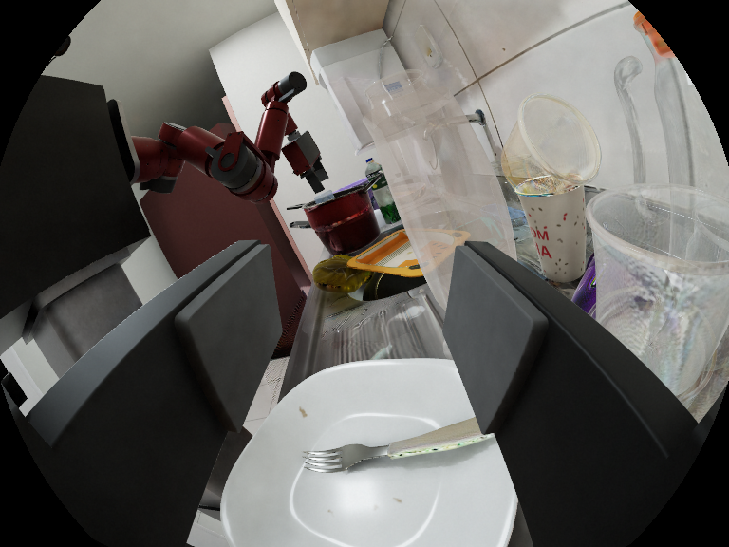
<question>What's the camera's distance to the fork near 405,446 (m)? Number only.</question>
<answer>0.153</answer>
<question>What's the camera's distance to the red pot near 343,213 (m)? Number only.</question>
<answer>0.643</answer>
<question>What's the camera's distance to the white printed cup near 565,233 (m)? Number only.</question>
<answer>0.216</answer>
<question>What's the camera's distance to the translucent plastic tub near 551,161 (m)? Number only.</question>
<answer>0.247</answer>
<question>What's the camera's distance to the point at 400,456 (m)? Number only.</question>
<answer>0.150</answer>
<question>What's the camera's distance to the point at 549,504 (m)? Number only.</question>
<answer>0.019</answer>
